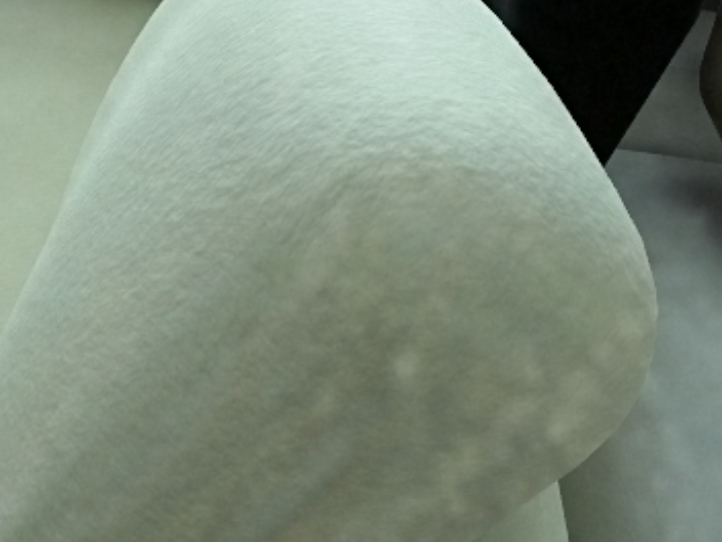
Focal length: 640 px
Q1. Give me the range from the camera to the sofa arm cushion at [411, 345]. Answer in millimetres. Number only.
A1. 95

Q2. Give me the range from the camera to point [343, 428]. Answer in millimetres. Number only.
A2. 101

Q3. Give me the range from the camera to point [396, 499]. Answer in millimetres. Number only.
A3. 108

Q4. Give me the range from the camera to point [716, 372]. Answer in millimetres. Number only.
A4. 387

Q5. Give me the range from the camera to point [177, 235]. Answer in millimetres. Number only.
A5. 121

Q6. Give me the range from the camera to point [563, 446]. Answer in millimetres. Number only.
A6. 108

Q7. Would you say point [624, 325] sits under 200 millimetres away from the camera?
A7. Yes.

